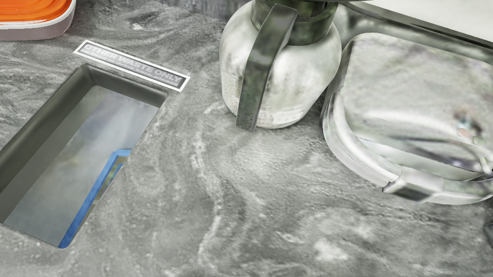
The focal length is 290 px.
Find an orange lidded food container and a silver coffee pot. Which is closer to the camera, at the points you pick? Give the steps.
Orange lidded food container: pixel (59, 28), depth ≈ 45.2 cm
Silver coffee pot: pixel (287, 51), depth ≈ 31.9 cm
Compare the depths: 31.9 < 45.2
Closer to the camera: silver coffee pot
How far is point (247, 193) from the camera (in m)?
0.367
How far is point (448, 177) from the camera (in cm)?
38.4
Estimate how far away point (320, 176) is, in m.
0.390
